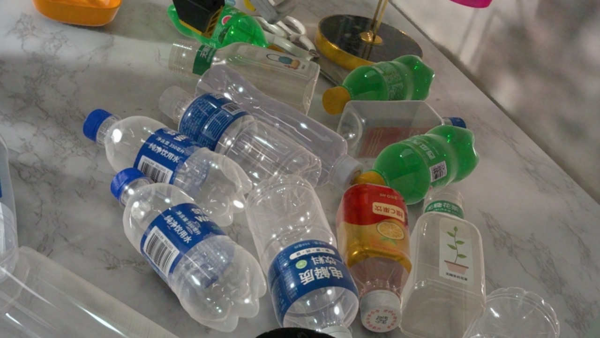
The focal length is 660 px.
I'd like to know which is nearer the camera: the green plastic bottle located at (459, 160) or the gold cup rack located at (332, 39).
the green plastic bottle

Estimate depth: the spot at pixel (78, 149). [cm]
60.9 cm

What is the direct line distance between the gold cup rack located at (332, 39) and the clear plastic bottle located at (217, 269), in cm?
51.8 cm

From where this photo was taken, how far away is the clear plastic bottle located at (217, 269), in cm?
45.0 cm

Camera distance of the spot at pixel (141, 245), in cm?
49.0 cm

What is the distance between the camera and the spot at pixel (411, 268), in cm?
52.9 cm

